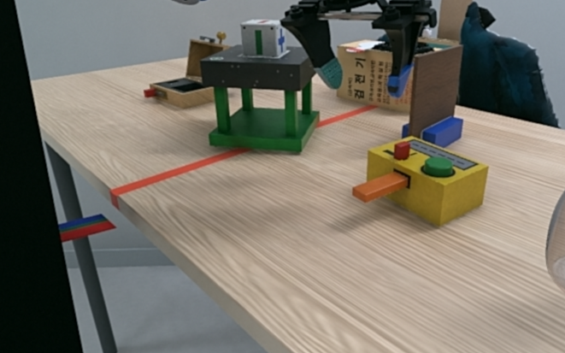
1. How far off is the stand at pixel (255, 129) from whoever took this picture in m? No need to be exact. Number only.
0.60
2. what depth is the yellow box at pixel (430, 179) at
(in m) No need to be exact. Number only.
0.38
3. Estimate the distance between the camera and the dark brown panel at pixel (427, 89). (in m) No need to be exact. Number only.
0.53
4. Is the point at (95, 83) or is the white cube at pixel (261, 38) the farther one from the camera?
point at (95, 83)
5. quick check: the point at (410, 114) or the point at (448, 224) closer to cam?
point at (448, 224)
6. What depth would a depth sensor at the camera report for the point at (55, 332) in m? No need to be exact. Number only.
0.44
